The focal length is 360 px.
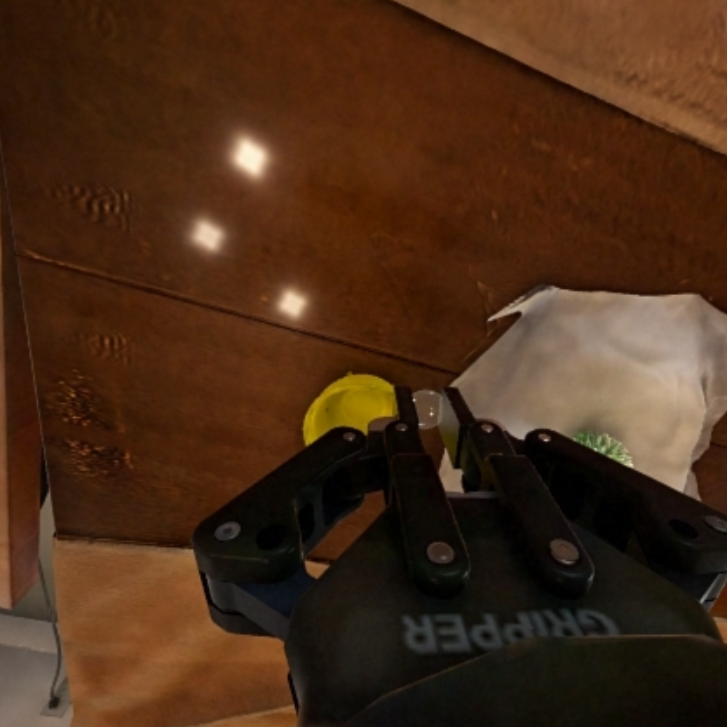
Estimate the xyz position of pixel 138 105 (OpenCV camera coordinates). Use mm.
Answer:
(-96, -111, 173)

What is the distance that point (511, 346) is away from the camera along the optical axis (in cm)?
20.1

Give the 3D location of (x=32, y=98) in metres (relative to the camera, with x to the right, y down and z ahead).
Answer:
(-0.141, -0.113, 0.175)

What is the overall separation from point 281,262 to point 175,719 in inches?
16.97

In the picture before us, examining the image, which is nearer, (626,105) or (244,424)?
(626,105)

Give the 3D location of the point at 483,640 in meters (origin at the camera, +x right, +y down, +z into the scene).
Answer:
(0.021, 0.048, 0.056)

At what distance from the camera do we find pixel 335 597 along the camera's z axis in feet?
0.213

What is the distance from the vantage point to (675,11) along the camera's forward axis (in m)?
0.141

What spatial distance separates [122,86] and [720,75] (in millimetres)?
252

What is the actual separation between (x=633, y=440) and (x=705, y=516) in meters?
0.159

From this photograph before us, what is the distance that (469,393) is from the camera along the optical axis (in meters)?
0.211

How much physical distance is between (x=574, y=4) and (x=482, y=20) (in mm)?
36

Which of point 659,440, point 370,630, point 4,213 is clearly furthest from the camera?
point 4,213

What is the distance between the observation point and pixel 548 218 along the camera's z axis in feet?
0.583

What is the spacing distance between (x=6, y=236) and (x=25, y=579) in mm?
363

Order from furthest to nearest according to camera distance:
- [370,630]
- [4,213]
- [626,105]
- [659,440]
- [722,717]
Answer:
[4,213] → [659,440] → [626,105] → [370,630] → [722,717]

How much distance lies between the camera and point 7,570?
362mm

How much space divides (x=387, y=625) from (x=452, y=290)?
165mm

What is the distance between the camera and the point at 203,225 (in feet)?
0.621

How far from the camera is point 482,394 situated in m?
0.210

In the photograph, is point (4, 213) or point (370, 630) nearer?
point (370, 630)

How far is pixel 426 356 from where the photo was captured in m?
0.207

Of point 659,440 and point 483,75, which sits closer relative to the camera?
point 483,75
